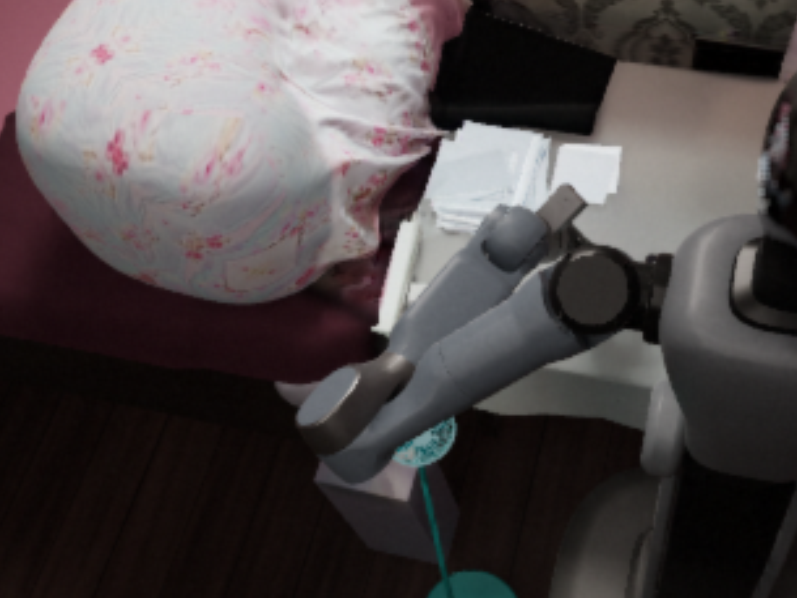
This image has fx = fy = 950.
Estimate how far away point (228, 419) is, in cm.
227.0
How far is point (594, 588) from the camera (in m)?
1.863
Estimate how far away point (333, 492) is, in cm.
183.5
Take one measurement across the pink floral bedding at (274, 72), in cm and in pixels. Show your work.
Physical span ≈ 64.8 cm
Edges: (64, 13), (428, 115)
Apparent span = √((428 - 64)² + (115 - 13)²) = 378 px
